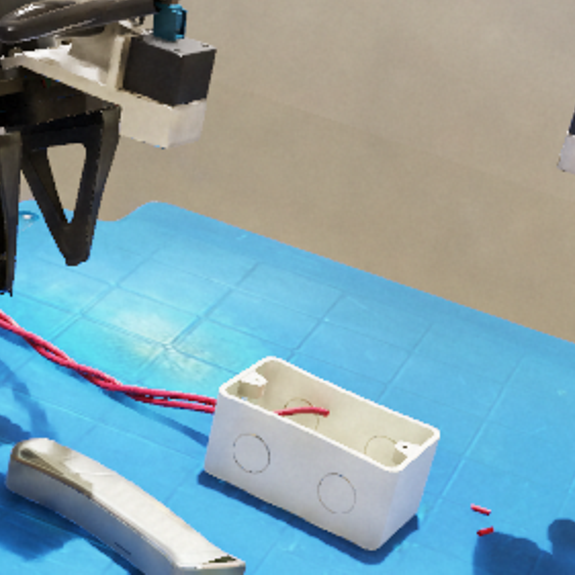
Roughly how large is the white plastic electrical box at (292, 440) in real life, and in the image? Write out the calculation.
True size ≈ 11.1 cm
Edges: (215, 406), (421, 497)
Size in the image = sqrt((421 - 215)^2 + (497 - 406)^2) = 225 px
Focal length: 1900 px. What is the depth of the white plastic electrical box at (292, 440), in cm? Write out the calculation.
Depth = focal length * true size / size in the image = 1900 * 11.1 / 225 = 93.7 cm
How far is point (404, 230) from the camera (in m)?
1.436
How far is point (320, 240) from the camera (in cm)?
146.1
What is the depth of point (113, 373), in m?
1.026
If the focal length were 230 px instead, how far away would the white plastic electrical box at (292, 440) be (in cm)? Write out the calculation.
Depth = focal length * true size / size in the image = 230 * 11.1 / 225 = 11.3 cm
